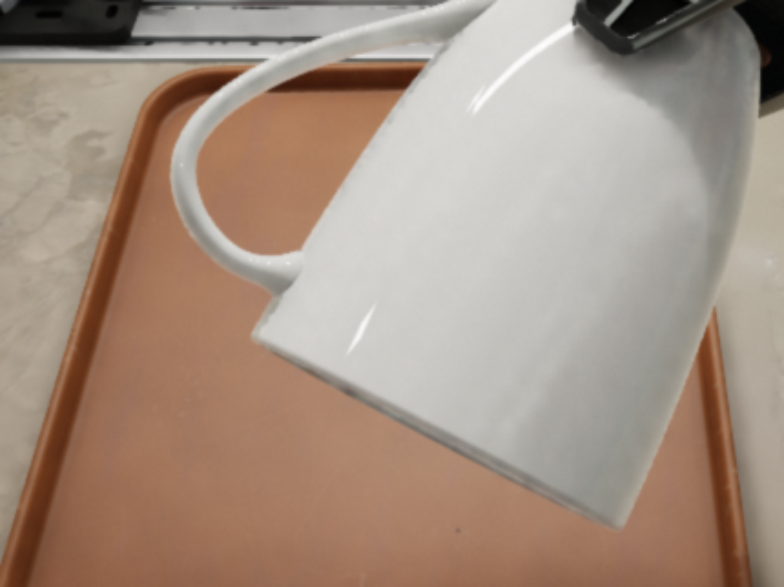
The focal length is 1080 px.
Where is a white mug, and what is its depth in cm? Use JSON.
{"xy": [484, 276], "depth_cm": 18.5}
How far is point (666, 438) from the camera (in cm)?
42.1
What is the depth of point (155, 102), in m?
0.54
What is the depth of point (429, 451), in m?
0.42
